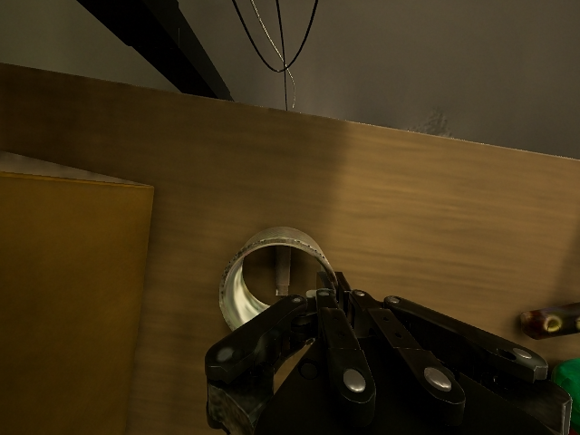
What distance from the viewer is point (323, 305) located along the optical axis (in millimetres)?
101

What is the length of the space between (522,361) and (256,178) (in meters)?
0.188

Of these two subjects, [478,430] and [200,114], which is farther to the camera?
[200,114]

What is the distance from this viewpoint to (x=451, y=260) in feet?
0.635

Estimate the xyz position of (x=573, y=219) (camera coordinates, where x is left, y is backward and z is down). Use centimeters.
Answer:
(-27.8, -18.7, 0.2)

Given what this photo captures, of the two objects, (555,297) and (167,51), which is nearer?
(555,297)

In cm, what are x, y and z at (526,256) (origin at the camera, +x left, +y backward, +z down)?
(-23.8, -19.2, 3.9)

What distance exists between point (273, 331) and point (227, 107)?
0.186 m

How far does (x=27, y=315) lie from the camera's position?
10.8 cm

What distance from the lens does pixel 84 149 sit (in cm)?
18.4

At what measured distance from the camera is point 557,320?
0.604ft

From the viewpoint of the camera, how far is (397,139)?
0.591 ft

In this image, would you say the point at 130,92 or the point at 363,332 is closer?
the point at 363,332

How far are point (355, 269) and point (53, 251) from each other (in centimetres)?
22.7

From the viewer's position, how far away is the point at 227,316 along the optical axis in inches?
5.39

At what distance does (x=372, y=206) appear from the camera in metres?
0.188

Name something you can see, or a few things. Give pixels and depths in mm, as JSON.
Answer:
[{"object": "memory stick", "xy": [285, 278], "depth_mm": 190}, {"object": "rectangular bar", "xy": [555, 319], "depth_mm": 184}, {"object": "tape roll", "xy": [234, 308], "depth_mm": 147}]

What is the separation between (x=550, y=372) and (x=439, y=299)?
153 mm
